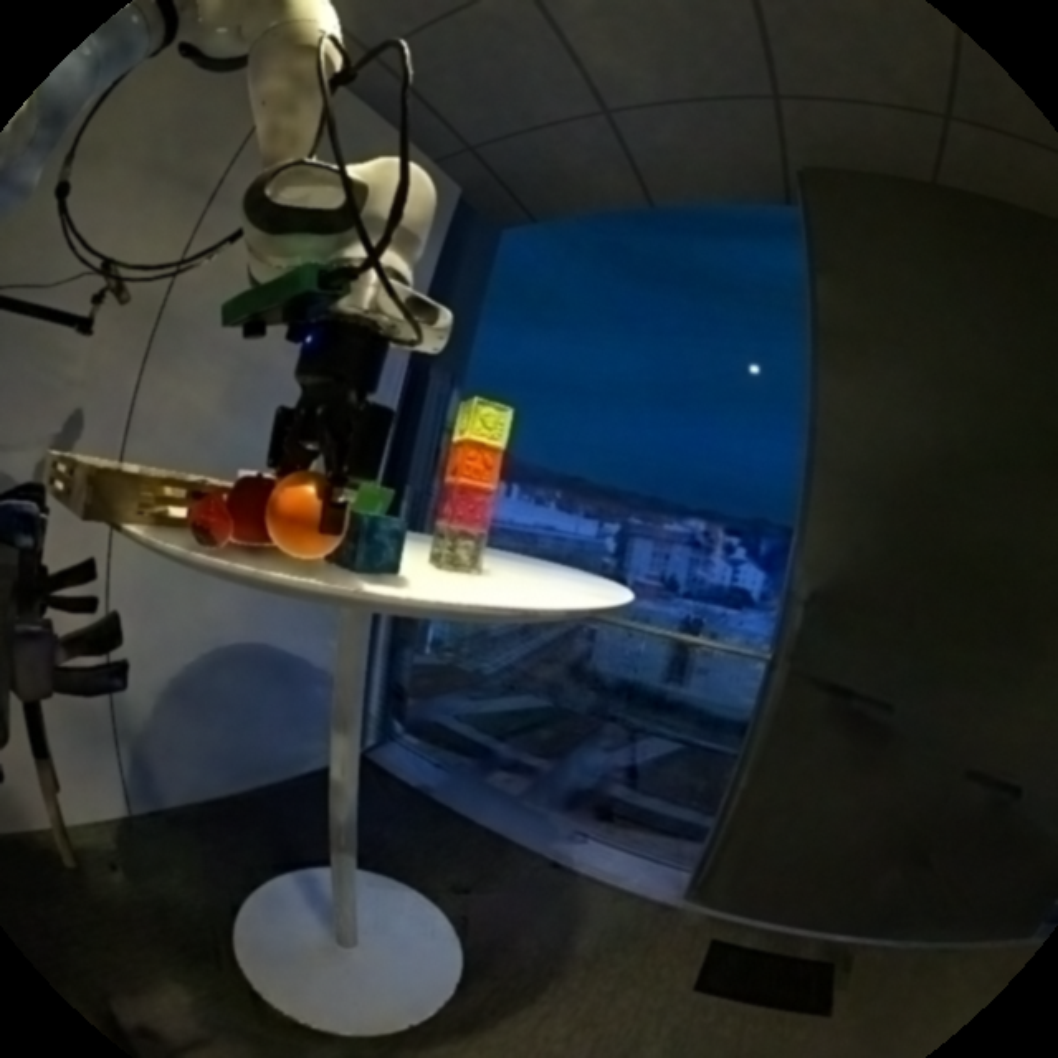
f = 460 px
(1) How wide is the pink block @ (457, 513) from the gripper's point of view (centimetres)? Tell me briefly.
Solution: 5.0 cm or so.
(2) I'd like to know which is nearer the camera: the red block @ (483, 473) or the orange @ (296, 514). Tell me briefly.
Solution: The orange, I think.
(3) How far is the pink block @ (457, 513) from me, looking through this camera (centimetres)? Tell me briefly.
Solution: Somewhere near 54.4 cm.
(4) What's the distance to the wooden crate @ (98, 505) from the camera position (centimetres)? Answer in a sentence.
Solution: It's roughly 29.0 cm from the lens.
